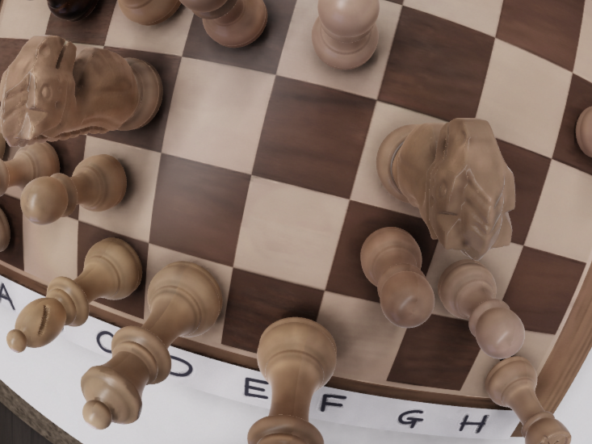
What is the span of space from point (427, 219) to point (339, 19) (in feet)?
0.179

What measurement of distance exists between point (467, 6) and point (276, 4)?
75mm

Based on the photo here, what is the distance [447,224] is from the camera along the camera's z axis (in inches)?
3.05

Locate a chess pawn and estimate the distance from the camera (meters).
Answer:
[244, 18], 0.119 meters

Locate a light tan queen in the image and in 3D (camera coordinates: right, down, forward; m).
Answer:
[116, 394], at (-0.050, 0.046, 0.089)

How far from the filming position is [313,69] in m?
0.136

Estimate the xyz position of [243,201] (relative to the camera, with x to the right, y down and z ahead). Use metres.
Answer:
(-0.021, -0.008, 0.152)

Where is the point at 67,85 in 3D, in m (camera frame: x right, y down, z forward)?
(-0.067, -0.038, 0.092)

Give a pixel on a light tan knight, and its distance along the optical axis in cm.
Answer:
(463, 187), 7.4 cm

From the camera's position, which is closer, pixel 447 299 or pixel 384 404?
pixel 447 299

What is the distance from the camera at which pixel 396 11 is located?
5.00 inches

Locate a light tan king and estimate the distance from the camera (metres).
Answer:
[306,345], 0.135 metres

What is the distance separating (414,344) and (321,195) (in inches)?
3.13

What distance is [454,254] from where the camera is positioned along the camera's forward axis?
0.148m

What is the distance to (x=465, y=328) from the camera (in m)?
0.156

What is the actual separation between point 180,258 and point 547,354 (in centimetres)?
18.4

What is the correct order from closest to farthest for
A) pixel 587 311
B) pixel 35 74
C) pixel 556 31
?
pixel 35 74 → pixel 556 31 → pixel 587 311

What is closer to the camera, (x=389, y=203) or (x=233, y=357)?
(x=389, y=203)

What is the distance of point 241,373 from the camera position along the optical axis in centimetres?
17.1

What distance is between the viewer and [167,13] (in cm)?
13.0

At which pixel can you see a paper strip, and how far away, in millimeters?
(429, 416), 168 millimeters

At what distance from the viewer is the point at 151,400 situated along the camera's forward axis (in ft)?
0.659
